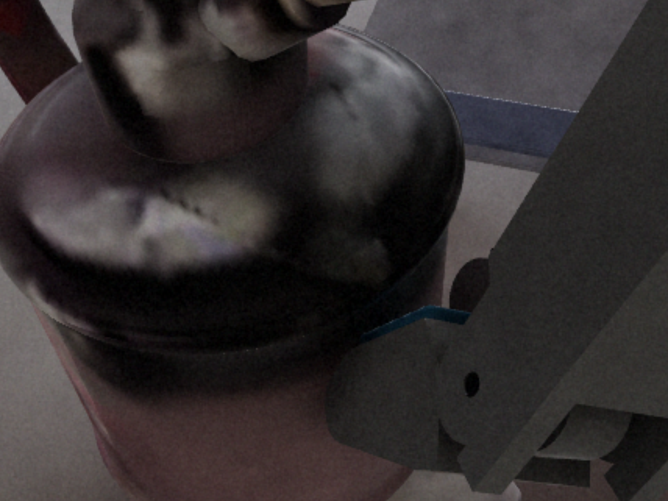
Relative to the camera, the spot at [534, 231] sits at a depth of 9.5 centimeters.
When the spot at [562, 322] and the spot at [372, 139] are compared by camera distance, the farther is the spot at [372, 139].
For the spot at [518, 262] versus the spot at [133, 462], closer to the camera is the spot at [518, 262].
